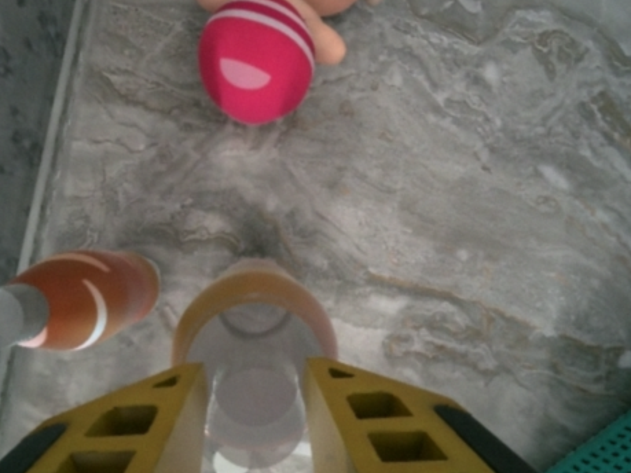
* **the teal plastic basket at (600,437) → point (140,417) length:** 39.8 centimetres
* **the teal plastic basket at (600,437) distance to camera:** 32.2 centimetres
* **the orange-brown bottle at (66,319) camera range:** 14.1 centimetres
